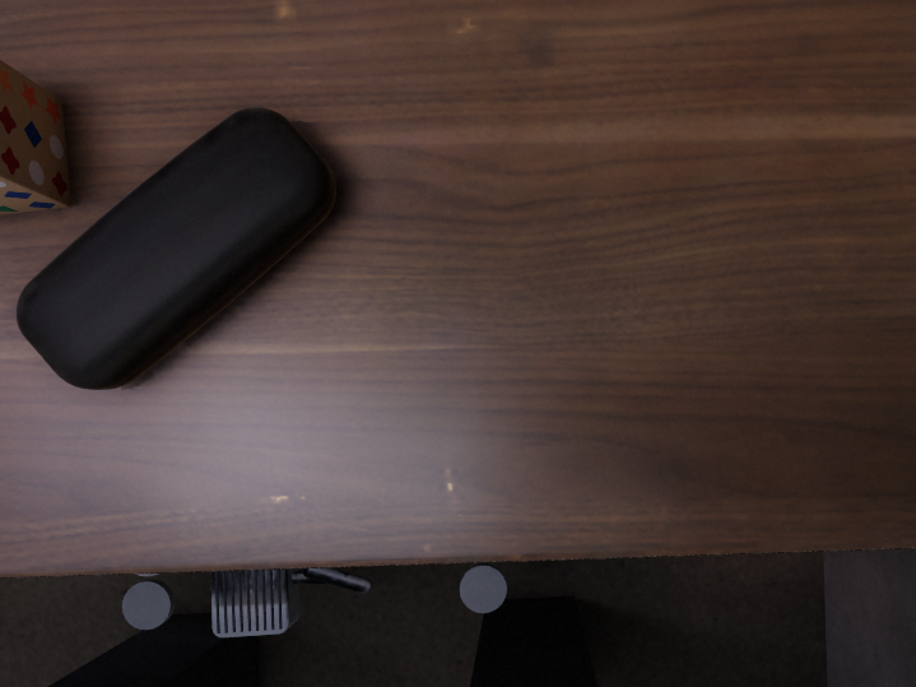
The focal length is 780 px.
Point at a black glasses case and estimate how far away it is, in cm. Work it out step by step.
Location: (260, 188)
Edges: (46, 361), (305, 139)
Apparent span = √((305 - 46)² + (361 - 139)²) = 341 px
Physical span ≈ 15.6 cm
Depth = focal length × physical span / apparent span = 780 × 15.6 / 341 = 35.7 cm
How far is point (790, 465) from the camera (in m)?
0.401
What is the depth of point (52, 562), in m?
0.389
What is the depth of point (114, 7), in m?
0.403
